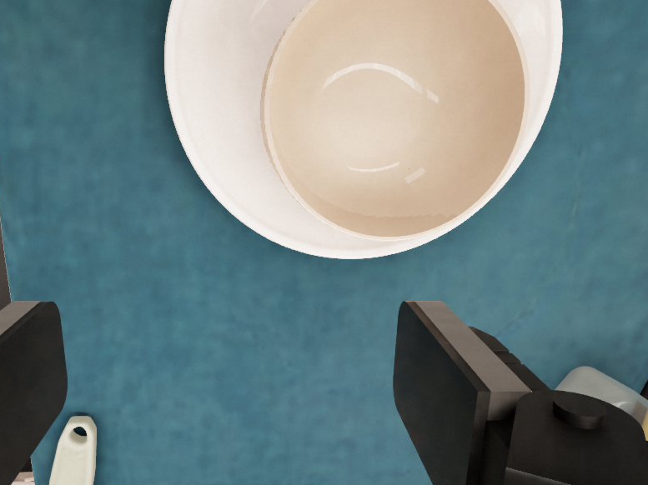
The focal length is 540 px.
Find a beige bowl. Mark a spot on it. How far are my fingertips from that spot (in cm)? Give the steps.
Where the fingertips would meet: pixel (229, 350), depth ≈ 10.4 cm
Beige bowl: pixel (416, 40), depth ≈ 27.4 cm
Forward = object depth − fingertip depth = 27.4 − 10.4 = 17.0 cm
Right of the fingertips ≈ 8.5 cm
Down from the fingertips ≈ -13.4 cm
Straight-line distance = √(forward² + right² + down²) = √(17.0² + 8.5² + (-13.4)²) = 23.3 cm
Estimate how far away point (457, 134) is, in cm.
28.2
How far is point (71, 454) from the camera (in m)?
0.37
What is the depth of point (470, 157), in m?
0.27
